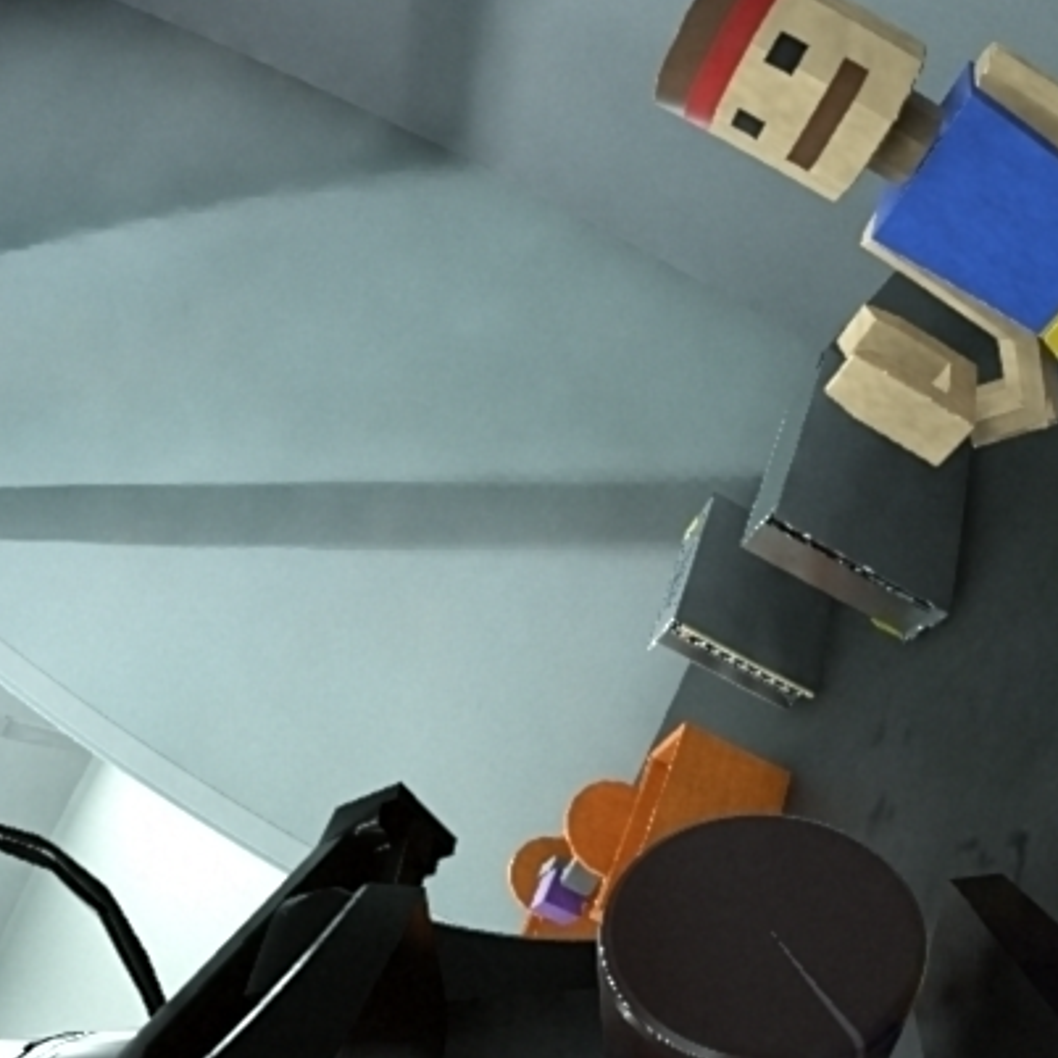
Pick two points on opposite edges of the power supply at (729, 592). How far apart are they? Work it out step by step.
Real span ≈ 10.5 cm
Opposite edges: (673, 570), (826, 631)
Span in pixels = sqrt((826 - 673)^2 + (631 - 570)^2) = 165 px
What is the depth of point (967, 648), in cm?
36.5
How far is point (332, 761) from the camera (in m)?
0.75
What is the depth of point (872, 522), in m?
0.41
